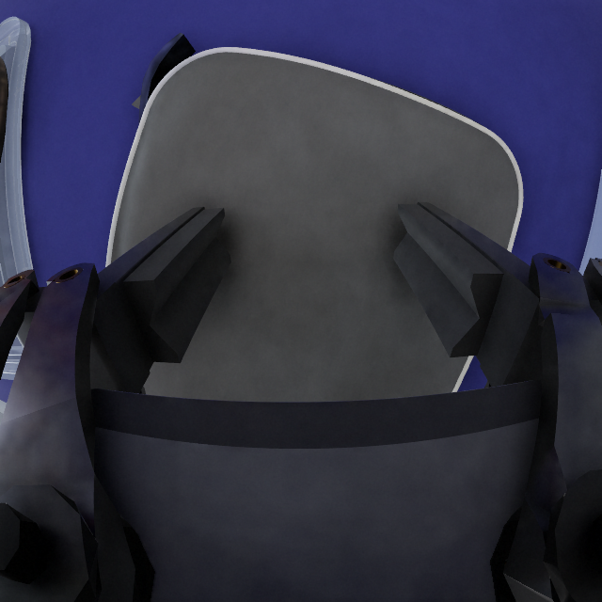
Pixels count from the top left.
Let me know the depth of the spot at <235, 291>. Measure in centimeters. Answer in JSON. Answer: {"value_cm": 12}
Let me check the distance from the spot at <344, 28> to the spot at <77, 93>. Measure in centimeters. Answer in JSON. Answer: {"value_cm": 16}
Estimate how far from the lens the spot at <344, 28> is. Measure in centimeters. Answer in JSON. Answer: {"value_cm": 11}
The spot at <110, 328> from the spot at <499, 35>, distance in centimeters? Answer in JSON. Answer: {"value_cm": 23}
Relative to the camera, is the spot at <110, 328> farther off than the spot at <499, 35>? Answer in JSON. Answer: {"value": false}
